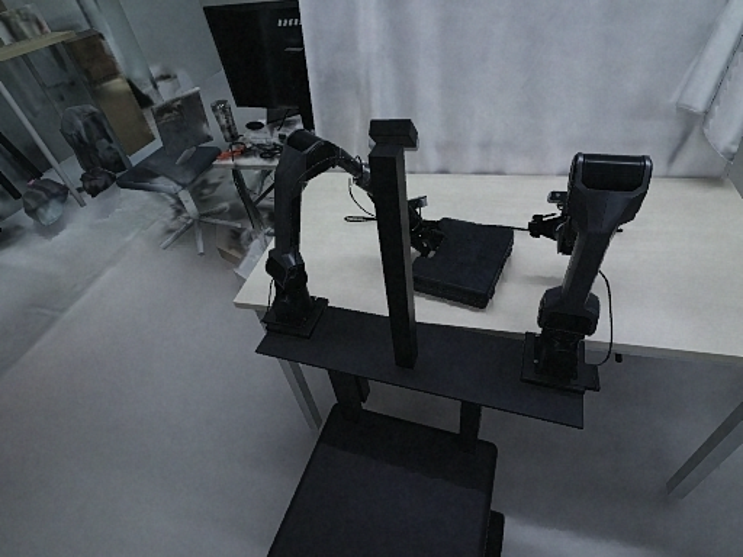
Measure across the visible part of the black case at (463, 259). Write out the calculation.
Real span ~ 21.6 cm
Edge pixels: (423, 249), (502, 270)
Span in the image = sqrt((502 - 423)**2 + (270 - 249)**2) = 82 px
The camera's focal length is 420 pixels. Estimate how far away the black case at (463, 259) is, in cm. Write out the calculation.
Distance from the camera = focal length * real span / span in the image = 420 * 21.6 / 82 = 110.6 cm
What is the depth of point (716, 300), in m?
0.954
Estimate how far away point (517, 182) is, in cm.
141.1
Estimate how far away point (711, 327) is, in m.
0.905
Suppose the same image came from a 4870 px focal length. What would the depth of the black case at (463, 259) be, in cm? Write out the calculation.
Distance from the camera = focal length * real span / span in the image = 4870 * 21.6 / 82 = 1282.8 cm
